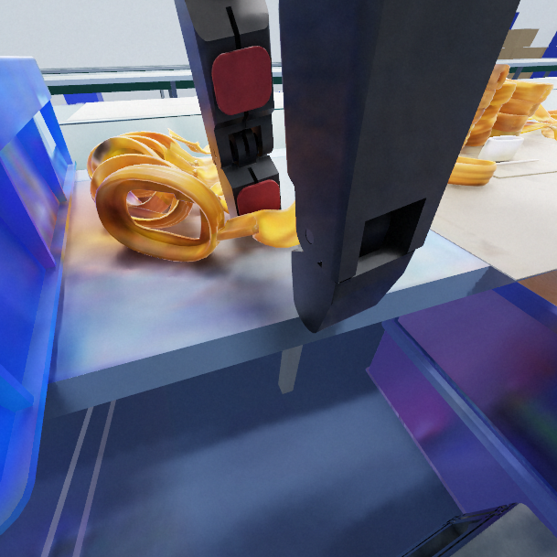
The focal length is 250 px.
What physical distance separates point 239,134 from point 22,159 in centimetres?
18.2

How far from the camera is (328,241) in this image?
8.9 centimetres

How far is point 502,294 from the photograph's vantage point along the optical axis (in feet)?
1.637

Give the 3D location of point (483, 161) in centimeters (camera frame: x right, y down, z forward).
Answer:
(23.4, -13.2, 34.0)

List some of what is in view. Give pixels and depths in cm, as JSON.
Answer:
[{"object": "twisted yellow-orange strip", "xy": [273, 225], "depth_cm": 20.1}, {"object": "white oval ring", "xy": [493, 149], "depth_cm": 39.0}]

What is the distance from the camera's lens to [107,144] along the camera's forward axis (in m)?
0.239

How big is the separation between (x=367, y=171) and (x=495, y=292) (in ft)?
1.944

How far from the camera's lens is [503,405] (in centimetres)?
54.8

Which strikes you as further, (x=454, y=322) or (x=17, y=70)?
(x=454, y=322)

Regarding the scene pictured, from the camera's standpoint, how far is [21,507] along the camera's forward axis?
0.068 metres

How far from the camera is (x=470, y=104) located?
7.5cm

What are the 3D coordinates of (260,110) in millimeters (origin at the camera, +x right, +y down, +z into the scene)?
(-14, -103, 165)

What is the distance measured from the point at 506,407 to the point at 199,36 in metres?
0.745

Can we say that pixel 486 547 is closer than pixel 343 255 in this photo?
No

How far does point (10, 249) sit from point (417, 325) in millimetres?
799

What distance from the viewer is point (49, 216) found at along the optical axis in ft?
0.653

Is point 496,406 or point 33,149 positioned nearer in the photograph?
point 33,149

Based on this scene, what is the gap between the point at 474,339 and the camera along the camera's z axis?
58.0cm
